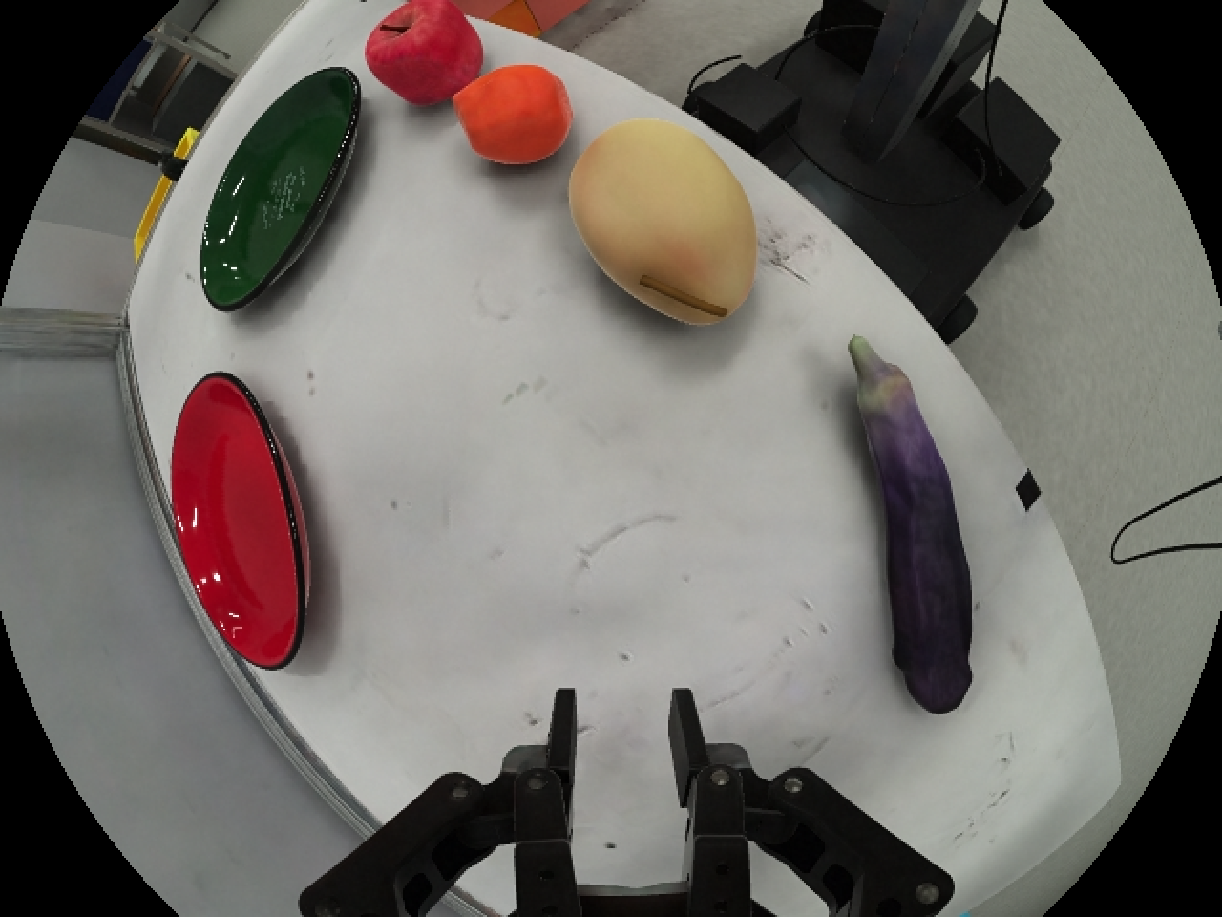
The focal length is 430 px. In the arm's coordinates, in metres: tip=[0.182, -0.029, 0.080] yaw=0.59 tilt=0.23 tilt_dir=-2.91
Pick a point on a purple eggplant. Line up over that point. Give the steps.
Purple eggplant: at (930, 665)
Where the gripper would land: (652, 619)
Error right in the image ~ 0.140 m
Error up in the image ~ -0.013 m
Image right, in the arm's axes = (cos(yaw), sin(yaw)) = (cos(0.59), sin(0.59)) = (0.831, 0.556)
Image up, in the arm's axes = (-sin(yaw), cos(yaw)) = (-0.556, 0.831)
Move = error right * image right + error up * image up = 0.140 * (0.831, 0.556) + (-0.013) * (-0.556, 0.831) = (0.124, 0.067) m
Target = tip + move = (0.182, -0.029) + (0.124, 0.067) = (0.306, 0.038) m
Distance to move = sqrt(0.124**2 + 0.067**2) = 0.141 m
Lined up before moving (within 0.02 m)? 0.141 >= 0.02, so no
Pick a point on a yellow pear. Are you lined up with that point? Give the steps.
Yellow pear: at (623, 199)
Where the gripper would land: (652, 619)
Error right in the image ~ -0.002 m
Error up in the image ~ 0.176 m
Image right, in the arm's axes = (cos(yaw), sin(yaw)) = (cos(0.59), sin(0.59)) = (0.831, 0.556)
Image up, in the arm's axes = (-sin(yaw), cos(yaw)) = (-0.556, 0.831)
Move = error right * image right + error up * image up = -0.002 * (0.831, 0.556) + 0.176 * (-0.556, 0.831) = (-0.100, 0.145) m
Target = tip + move = (0.182, -0.029) + (-0.100, 0.145) = (0.082, 0.116) m
Distance to move = sqrt((-0.100)**2 + 0.145**2) = 0.176 m
Lined up (within 0.02 m)? 0.176 >= 0.02, so no
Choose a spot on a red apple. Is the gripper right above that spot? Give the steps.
Red apple: at (403, 58)
Where the gripper would land: (652, 619)
Error right in the image ~ -0.135 m
Error up in the image ~ 0.320 m
Image right, in the arm's axes = (cos(yaw), sin(yaw)) = (cos(0.59), sin(0.59)) = (0.831, 0.556)
Image up, in the arm's axes = (-sin(yaw), cos(yaw)) = (-0.556, 0.831)
Move = error right * image right + error up * image up = -0.135 * (0.831, 0.556) + 0.320 * (-0.556, 0.831) = (-0.290, 0.191) m
Target = tip + move = (0.182, -0.029) + (-0.290, 0.191) = (-0.108, 0.162) m
Distance to move = sqrt((-0.290)**2 + 0.191**2) = 0.347 m
Lined up (within 0.02 m)? 0.347 >= 0.02, so no
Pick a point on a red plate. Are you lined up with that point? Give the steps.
Red plate: at (224, 470)
Where the gripper would land: (652, 619)
Error right in the image ~ -0.377 m
Error up in the image ~ 0.063 m
Image right, in the arm's axes = (cos(yaw), sin(yaw)) = (cos(0.59), sin(0.59)) = (0.831, 0.556)
Image up, in the arm's axes = (-sin(yaw), cos(yaw)) = (-0.556, 0.831)
Move = error right * image right + error up * image up = -0.377 * (0.831, 0.556) + 0.063 * (-0.556, 0.831) = (-0.348, -0.157) m
Target = tip + move = (0.182, -0.029) + (-0.348, -0.157) = (-0.166, -0.186) m
Distance to move = sqrt((-0.348)**2 + (-0.157)**2) = 0.382 m
Lined up (within 0.02 m)? 0.382 >= 0.02, so no
